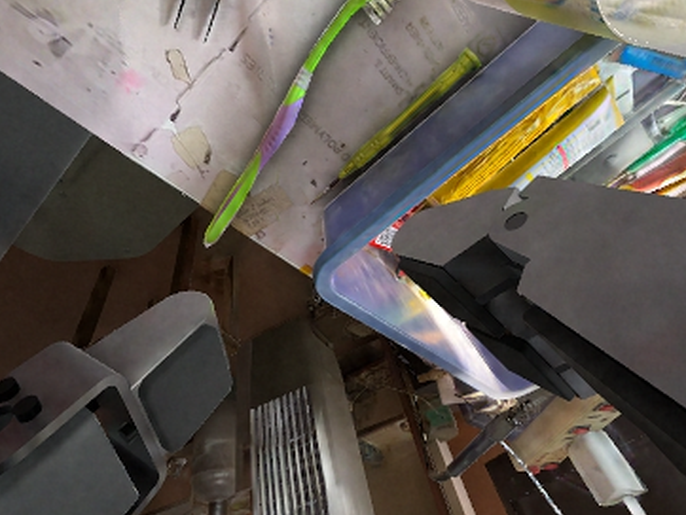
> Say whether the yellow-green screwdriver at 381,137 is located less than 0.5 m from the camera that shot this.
yes
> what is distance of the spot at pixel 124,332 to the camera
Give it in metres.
0.084 m
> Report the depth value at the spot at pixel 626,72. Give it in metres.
0.221 m
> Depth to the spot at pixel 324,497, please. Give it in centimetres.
117.3 cm
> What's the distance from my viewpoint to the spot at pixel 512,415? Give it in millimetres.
408 mm
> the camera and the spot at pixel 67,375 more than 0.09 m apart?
no
